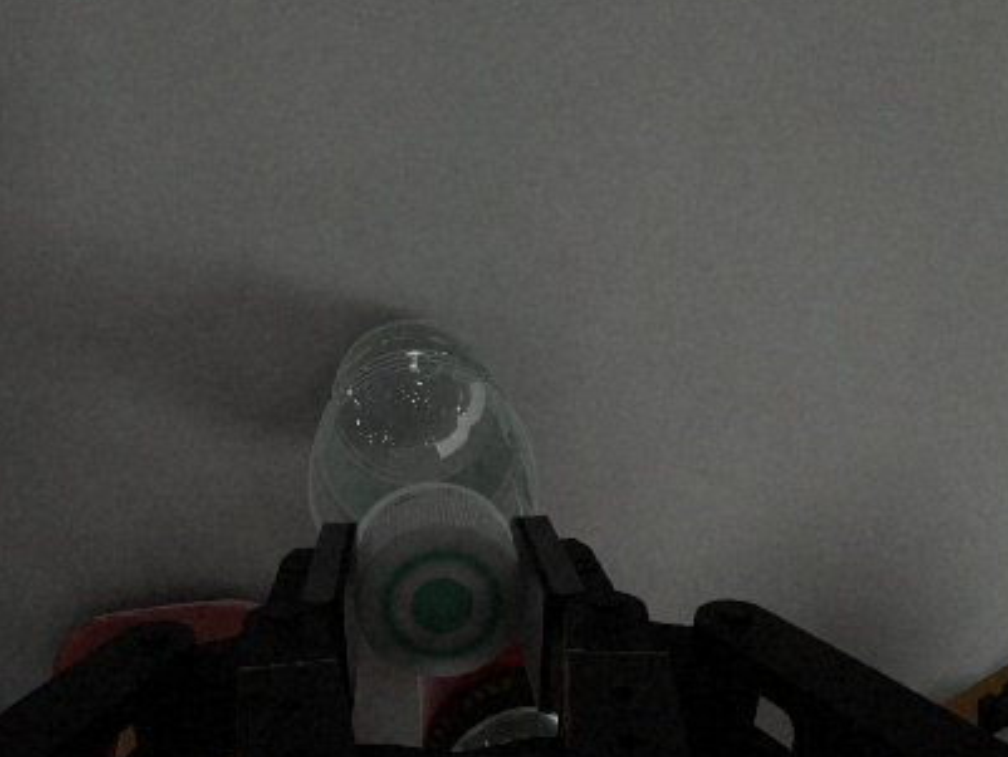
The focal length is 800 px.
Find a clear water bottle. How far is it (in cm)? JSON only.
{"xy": [395, 423], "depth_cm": 16.9}
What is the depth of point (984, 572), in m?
0.348
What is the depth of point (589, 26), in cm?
27.8
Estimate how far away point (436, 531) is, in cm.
13.2
